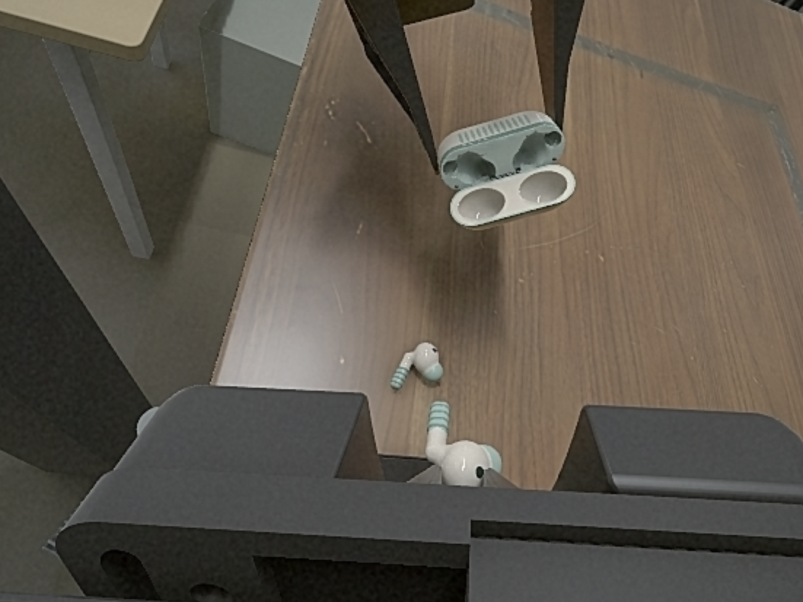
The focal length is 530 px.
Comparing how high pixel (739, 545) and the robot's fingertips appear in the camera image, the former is lower.
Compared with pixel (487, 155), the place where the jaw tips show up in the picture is lower.
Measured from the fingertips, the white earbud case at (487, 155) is 156 mm away.
